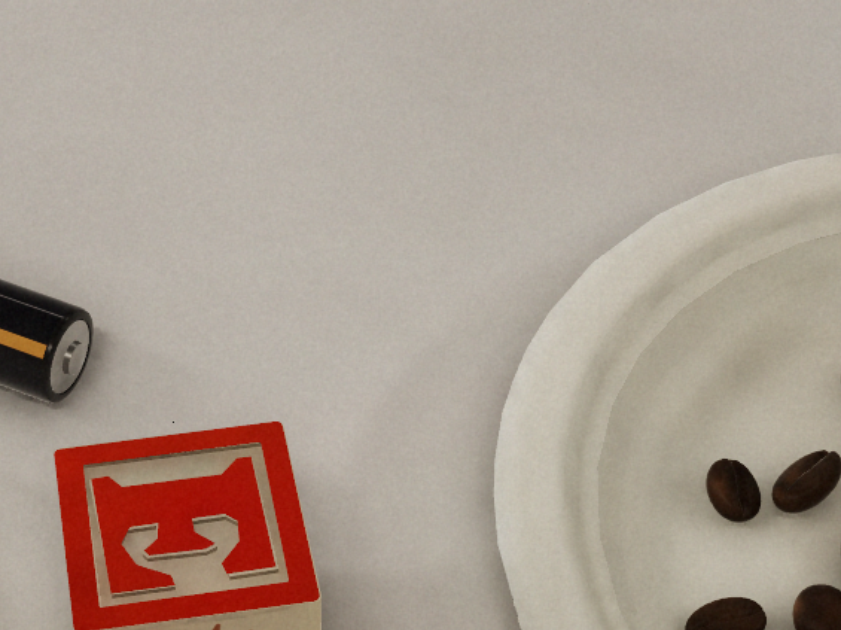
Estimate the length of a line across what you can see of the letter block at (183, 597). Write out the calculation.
Real size ≈ 2.9 cm
Edge pixels: (71, 612), (318, 581)
Apparent size = √((318 - 71)² + (612 - 581)²) = 249 px
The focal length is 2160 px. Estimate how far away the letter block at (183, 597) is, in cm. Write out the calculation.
Distance from the camera = focal length · real size / apparent size = 2160 · 2.9 / 249 = 25.2 cm
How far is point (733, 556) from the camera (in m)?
0.296
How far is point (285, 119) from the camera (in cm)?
36.1
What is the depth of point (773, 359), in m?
0.320
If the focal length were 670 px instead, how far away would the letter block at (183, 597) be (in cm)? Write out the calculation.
Distance from the camera = focal length · real size / apparent size = 670 · 2.9 / 249 = 7.8 cm
